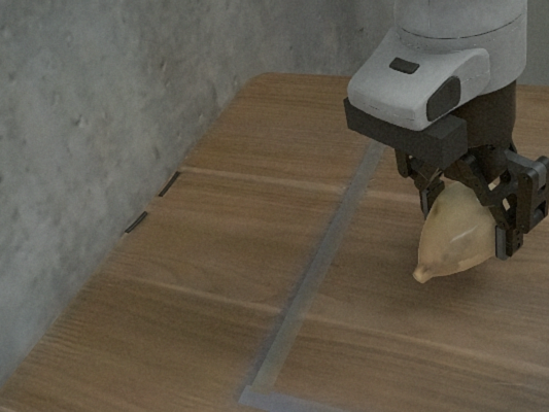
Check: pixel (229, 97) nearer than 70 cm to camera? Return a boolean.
False

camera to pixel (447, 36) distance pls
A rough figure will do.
Approximately 47 cm

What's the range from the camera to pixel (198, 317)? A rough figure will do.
Approximately 68 cm

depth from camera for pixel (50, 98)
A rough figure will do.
Approximately 68 cm

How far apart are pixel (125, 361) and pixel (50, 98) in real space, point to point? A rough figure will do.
Approximately 26 cm

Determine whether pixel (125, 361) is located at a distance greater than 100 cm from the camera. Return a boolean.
False

